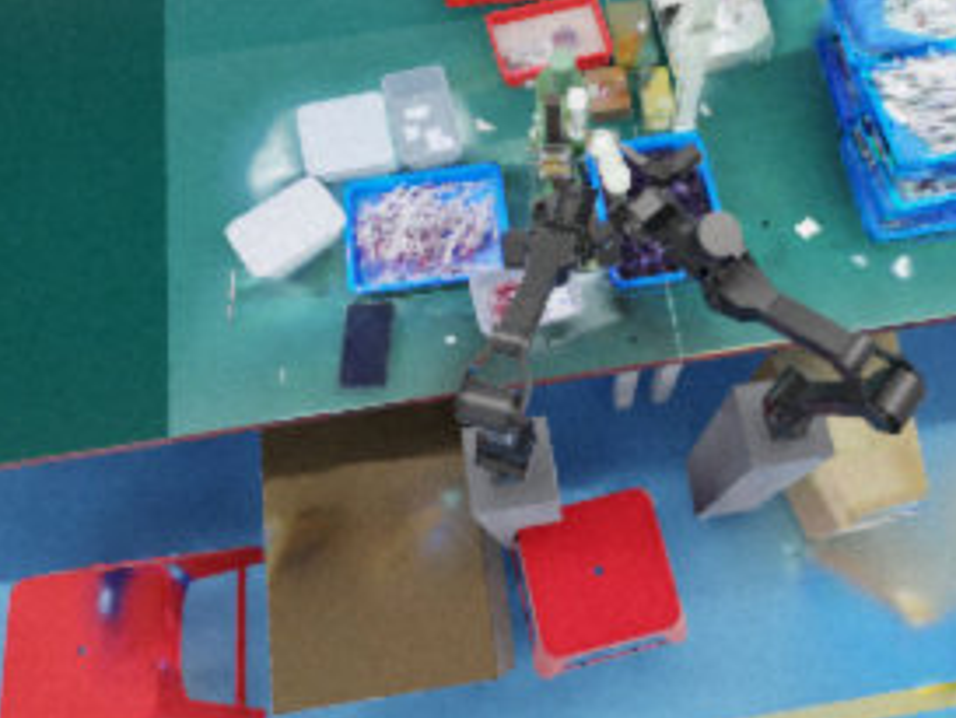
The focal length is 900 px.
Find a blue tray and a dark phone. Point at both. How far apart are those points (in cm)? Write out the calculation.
Blue tray: at (379, 183), depth ≈ 159.3 cm
Dark phone: at (355, 373), depth ≈ 150.3 cm
Offset across the image ≈ 32.9 cm
Depth offset = 159.3 − 150.3 = 9.0 cm
Total distance = √(offset across the image² + depth offset²) = √(32.9² + 9.0²) = 34.1 cm
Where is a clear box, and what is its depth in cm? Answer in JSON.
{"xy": [414, 82], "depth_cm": 166.4}
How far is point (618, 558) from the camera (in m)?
1.73
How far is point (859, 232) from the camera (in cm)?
160.0
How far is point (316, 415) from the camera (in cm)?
149.2
